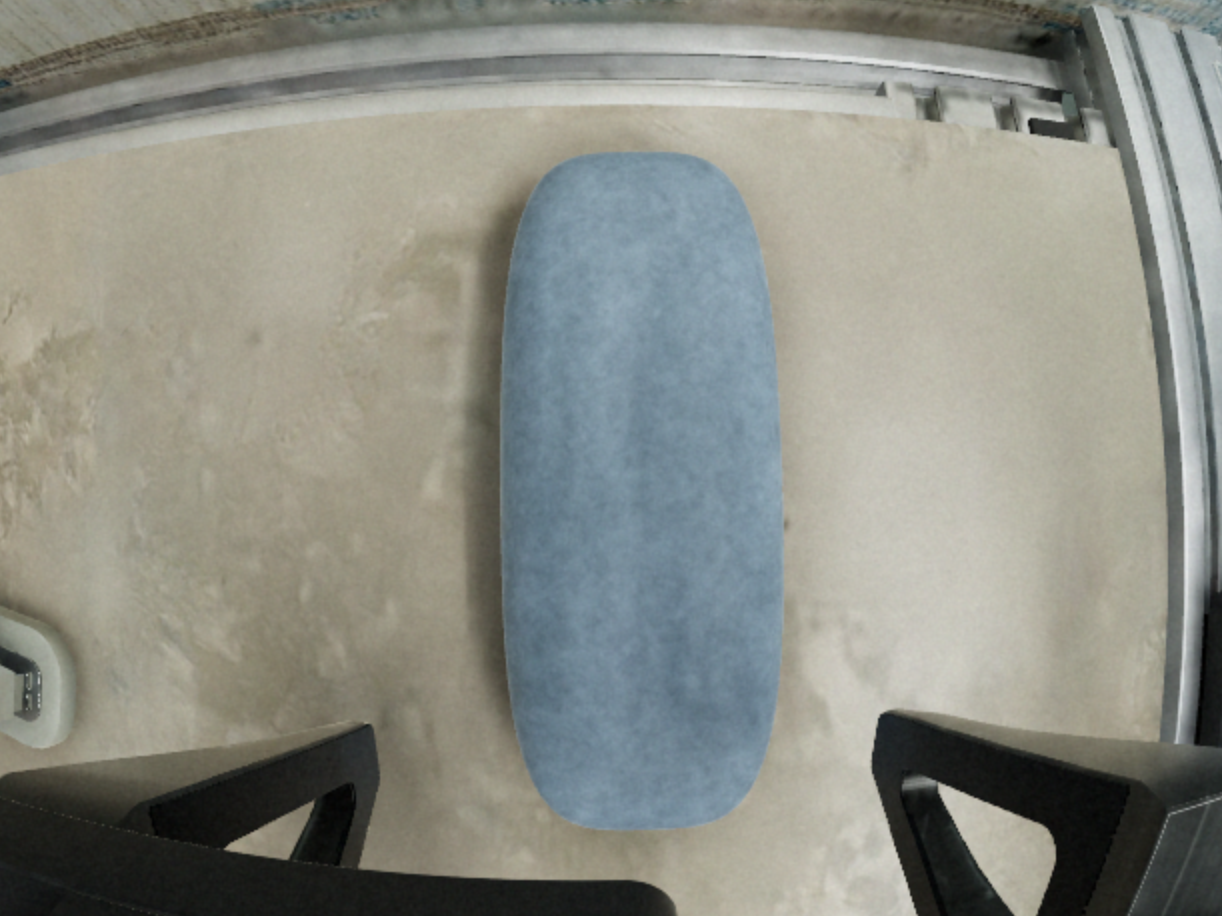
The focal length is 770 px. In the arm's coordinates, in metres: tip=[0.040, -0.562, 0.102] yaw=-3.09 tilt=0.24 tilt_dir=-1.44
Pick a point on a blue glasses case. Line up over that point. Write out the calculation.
Blue glasses case: pixel (675, 345)
Spot straight below the gripper: (625, 716)
Gap right in the picture ≈ 0.011 m
Gap up in the picture ≈ 0.079 m
Picture right, in the arm's axes = (cos(yaw), sin(yaw)) = (cos(-3.09), sin(-3.09)) = (-0.999, -0.052)
Picture up, in the arm's axes = (-sin(yaw), cos(yaw)) = (0.052, -0.999)
Move = gap right · picture right + gap up · picture up = 0.011 · (-0.999, -0.052) + 0.079 · (0.052, -0.999) = (-0.007, -0.079) m
Target = tip + move = (0.040, -0.562) + (-0.007, -0.079) = (0.033, -0.641) m
Distance to move = √((-0.007)² + (-0.079)²) = 0.079 m
Already lined up (within 0.02 m)? 0.079 ≥ 0.02, so no
